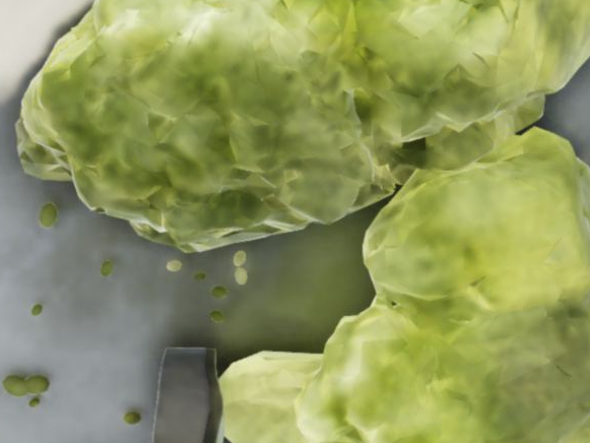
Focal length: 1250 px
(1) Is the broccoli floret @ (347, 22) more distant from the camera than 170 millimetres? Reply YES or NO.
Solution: NO
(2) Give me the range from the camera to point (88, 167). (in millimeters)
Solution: 129 millimetres or so.
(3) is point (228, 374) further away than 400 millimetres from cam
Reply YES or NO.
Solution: NO
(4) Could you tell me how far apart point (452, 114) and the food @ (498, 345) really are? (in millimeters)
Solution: ~25 millimetres
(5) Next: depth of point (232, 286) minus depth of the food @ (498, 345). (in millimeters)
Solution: Estimated 36 millimetres.
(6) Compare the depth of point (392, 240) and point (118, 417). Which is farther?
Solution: Point (118, 417) is further.
